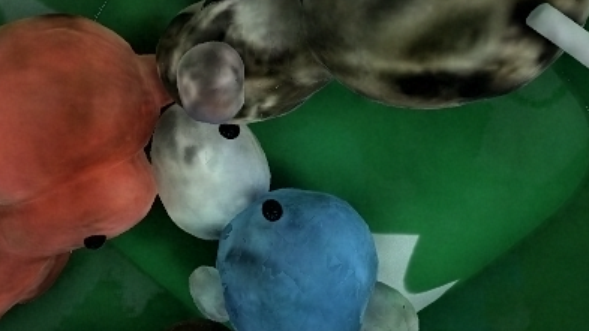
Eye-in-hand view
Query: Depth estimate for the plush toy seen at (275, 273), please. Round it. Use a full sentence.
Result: The plush toy seen at (275, 273) lies at roughly 6 cm from the camera.
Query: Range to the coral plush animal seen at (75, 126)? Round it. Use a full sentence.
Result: The estimated depth of the coral plush animal seen at (75, 126) from the camera is 6 cm.
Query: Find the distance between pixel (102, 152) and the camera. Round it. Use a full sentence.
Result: Pixel (102, 152) sits 6 cm from the camera.
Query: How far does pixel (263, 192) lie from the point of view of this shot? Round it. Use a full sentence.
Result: The depth of pixel (263, 192) is 7 cm.
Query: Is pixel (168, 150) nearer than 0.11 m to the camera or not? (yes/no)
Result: yes
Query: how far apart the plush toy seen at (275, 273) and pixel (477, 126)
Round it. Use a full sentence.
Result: Between the plush toy seen at (275, 273) and pixel (477, 126), the distance is 5 cm.
